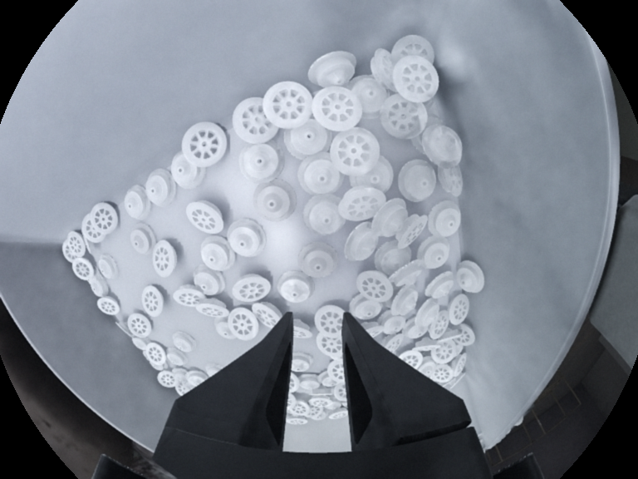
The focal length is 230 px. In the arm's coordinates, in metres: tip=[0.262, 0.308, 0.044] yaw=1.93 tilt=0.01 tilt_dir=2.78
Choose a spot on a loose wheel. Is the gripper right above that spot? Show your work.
Loose wheel: at (200, 217)
Spot straight below the gripper: (317, 272)
Error right in the picture ≈ -0.076 m
Error up in the picture ≈ 0.040 m
Picture right, in the arm's axes = (cos(yaw), sin(yaw)) = (cos(1.93), sin(1.93)) = (-0.352, 0.936)
Picture up, in the arm's axes = (-sin(yaw), cos(yaw)) = (-0.936, -0.352)
Move = error right · picture right + error up · picture up = -0.076 · (-0.352, 0.936) + 0.040 · (-0.936, -0.352) = (-0.011, -0.085) m
Goal = tip + move = (0.262, 0.308) + (-0.011, -0.085) = (0.251, 0.223) m
Length of the move = √((-0.011)² + (-0.085)²) = 0.086 m
Lined up (within 0.02 m)? 0.086 ≥ 0.02, so no
